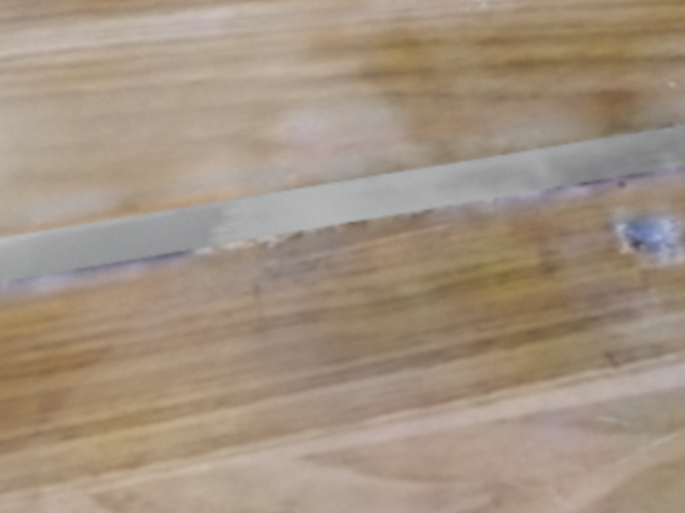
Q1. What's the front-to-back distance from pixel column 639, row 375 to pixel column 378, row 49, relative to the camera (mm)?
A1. 77 millimetres

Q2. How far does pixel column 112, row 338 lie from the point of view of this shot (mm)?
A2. 357 millimetres

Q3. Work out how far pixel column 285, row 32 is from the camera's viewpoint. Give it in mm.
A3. 422 millimetres

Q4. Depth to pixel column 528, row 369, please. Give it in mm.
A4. 342 millimetres

